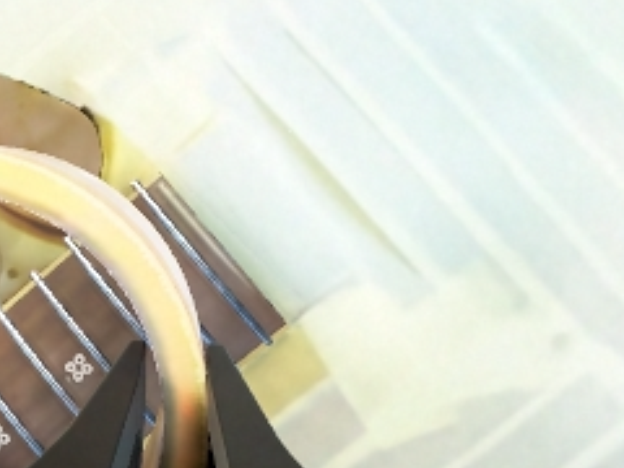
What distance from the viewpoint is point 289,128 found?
0.534 ft

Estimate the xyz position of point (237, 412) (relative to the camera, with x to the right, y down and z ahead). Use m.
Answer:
(-0.012, 0.024, 0.082)

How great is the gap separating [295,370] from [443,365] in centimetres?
4.2

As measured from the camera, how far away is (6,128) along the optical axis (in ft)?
0.768

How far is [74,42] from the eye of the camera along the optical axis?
0.144 m

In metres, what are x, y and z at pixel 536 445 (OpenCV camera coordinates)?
(0.057, 0.057, 0.192)

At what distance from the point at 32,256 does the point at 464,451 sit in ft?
0.617

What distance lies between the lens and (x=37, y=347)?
0.145 metres

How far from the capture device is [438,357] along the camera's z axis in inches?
7.17

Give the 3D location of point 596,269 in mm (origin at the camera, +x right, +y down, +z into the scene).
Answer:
(75, 7, 189)

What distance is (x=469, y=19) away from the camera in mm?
171

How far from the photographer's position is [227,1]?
0.153 metres

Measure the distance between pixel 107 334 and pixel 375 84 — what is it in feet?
0.344

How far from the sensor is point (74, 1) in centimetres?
14.2

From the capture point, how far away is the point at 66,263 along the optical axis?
0.475 feet

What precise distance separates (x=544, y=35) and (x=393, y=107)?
4.8 cm
